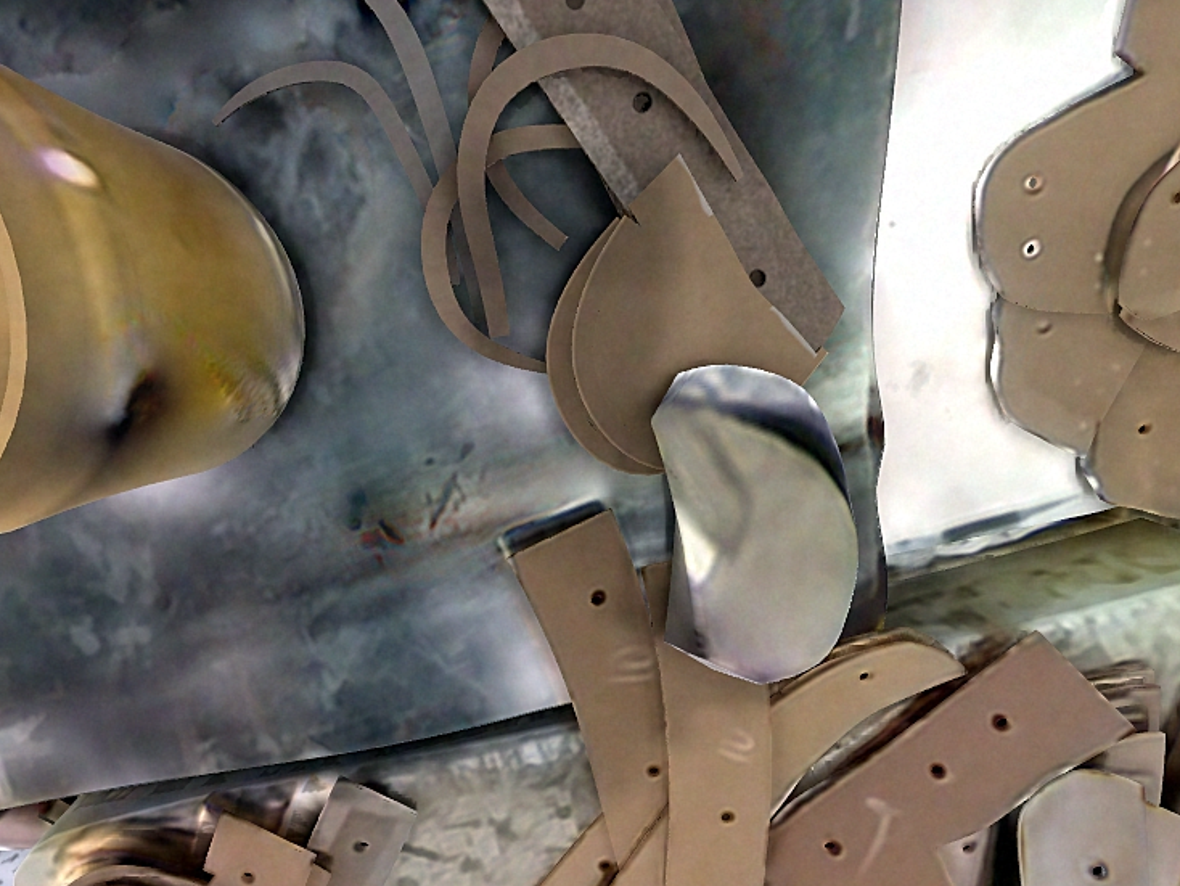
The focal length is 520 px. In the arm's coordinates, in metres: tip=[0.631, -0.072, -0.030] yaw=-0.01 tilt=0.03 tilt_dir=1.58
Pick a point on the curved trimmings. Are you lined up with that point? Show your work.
Curved trimmings: at (470, 217)
Where the gripper would land: (524, 645)
Error right in the image ≈ -0.014 m
Error up in the image ≈ 0.126 m
Image right, in the arm's axes = (cos(yaw), sin(yaw)) = (cos(-0.01), sin(-0.01)) = (1.000, -0.010)
Image up, in the arm's axes = (-sin(yaw), cos(yaw)) = (0.010, 1.000)
Move = error right · image right + error up · image up = -0.014 · (1.000, -0.010) + 0.126 · (0.010, 1.000) = (-0.013, 0.126) m
Goal = tip + move = (0.631, -0.072) + (-0.013, 0.126) = (0.618, 0.054) m
Length of the move = √((-0.013)² + 0.126²) = 0.127 m
Lined up (within 0.02 m)? 0.127 ≥ 0.02, so no
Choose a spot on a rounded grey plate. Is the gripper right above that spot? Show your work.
Rounded grey plate: at (794, 507)
Where the gripper would land: (524, 645)
Error right in the image ≈ 0.070 m
Error up in the image ≈ 0.054 m
Image right, in the arm's axes = (cos(yaw), sin(yaw)) = (cos(-0.01), sin(-0.01)) = (1.000, -0.010)
Image up, in the arm's axes = (-sin(yaw), cos(yaw)) = (0.010, 1.000)
Move = error right · image right + error up · image up = 0.070 · (1.000, -0.010) + 0.054 · (0.010, 1.000) = (0.071, 0.053) m
Goal = tip + move = (0.631, -0.072) + (0.071, 0.053) = (0.702, -0.019) m
Length of the move = √(0.071² + 0.053²) = 0.089 m
Lined up (within 0.02 m)? 0.089 ≥ 0.02, so no
